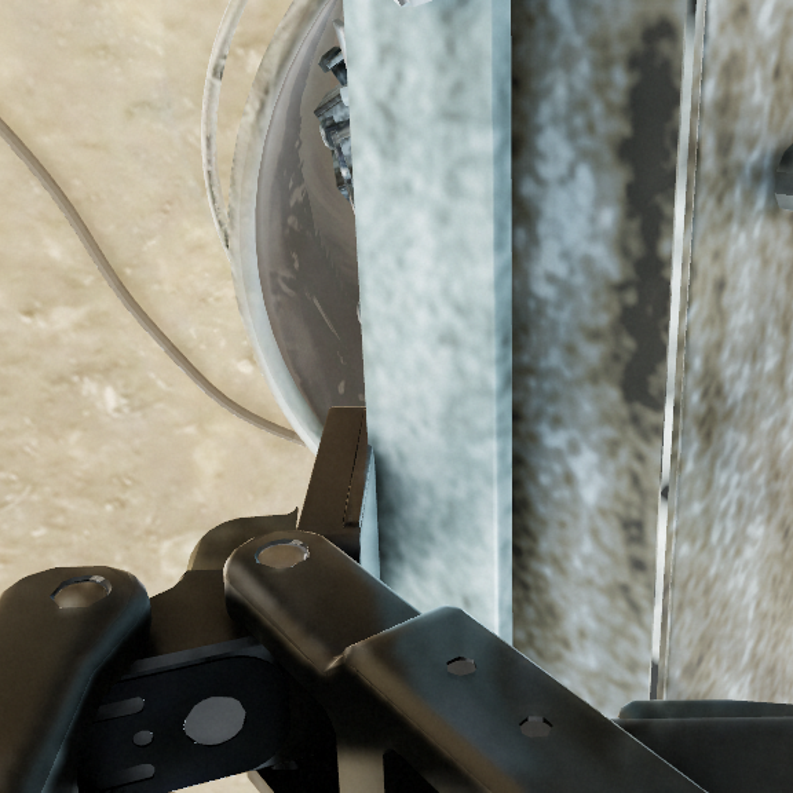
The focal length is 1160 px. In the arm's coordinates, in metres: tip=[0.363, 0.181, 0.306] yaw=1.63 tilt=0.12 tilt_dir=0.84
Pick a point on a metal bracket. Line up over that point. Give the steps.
Metal bracket: at (335, 132)
Spot straight below the gripper: (461, 28)
Error right in the picture ≈ -0.054 m
Error up in the picture ≈ -0.056 m
Picture right, in the arm's axes = (cos(yaw), sin(yaw)) = (cos(1.63), sin(1.63)) = (-0.059, 0.998)
Picture up, in the arm's axes = (-sin(yaw), cos(yaw)) = (-0.998, -0.059)
Move = error right * picture right + error up * picture up = -0.054 * (-0.059, 0.998) + (-0.056) * (-0.998, -0.059) = (0.059, -0.051) m
New position = tip + move = (0.363, 0.181) + (0.059, -0.051) = (0.422, 0.130) m
Length of the move = sqrt(0.059^2 + (-0.051)^2) = 0.078 m
Lined up to begin with (within 0.02 m)? 0.078 >= 0.02, so no
